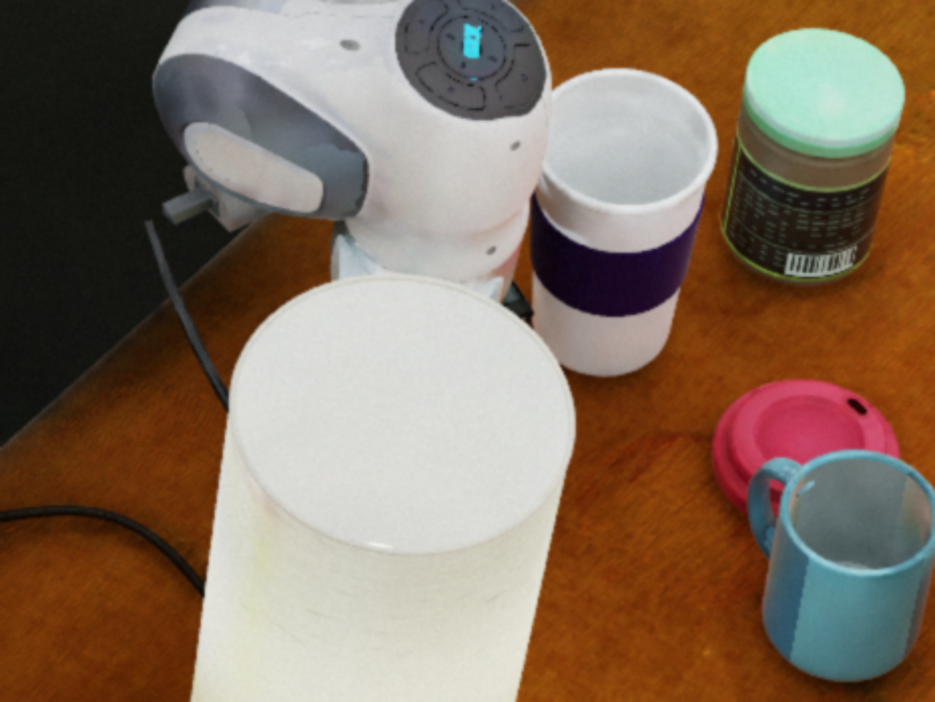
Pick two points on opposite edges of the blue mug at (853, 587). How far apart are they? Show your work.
Real size ≈ 11.3 cm
Edges: (837, 451), (865, 679)
Size in the image = √((865 - 837)² + (679 - 451)²) = 230 px
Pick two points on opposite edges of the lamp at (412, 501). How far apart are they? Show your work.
Real size ≈ 13.8 cm
Edges: (221, 477), (555, 519)
Size in the image = √((555 - 221)² + (519 - 477)²) = 337 px
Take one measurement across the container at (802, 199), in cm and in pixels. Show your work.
Real size ≈ 8.2 cm
Edges: (724, 183), (878, 215)
Size in the image = √((878 - 724)² + (215 - 183)²) = 157 px
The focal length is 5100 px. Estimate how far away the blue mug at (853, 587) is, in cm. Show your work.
Depth = focal length × real size / size in the image = 5100 × 11.3 / 230 = 250.6 cm
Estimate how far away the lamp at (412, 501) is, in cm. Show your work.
Depth = focal length × real size / size in the image = 5100 × 13.8 / 337 = 208.8 cm
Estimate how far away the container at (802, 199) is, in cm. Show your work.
Depth = focal length × real size / size in the image = 5100 × 8.2 / 157 = 266.4 cm
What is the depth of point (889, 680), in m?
2.504
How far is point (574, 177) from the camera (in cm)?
258.7
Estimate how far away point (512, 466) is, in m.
2.196
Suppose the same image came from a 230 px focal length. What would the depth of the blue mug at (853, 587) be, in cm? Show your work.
Depth = focal length × real size / size in the image = 230 × 11.3 / 230 = 11.3 cm
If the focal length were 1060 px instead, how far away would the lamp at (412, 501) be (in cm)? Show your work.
Depth = focal length × real size / size in the image = 1060 × 13.8 / 337 = 43.4 cm
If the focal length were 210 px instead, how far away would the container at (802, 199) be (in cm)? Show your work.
Depth = focal length × real size / size in the image = 210 × 8.2 / 157 = 11.0 cm
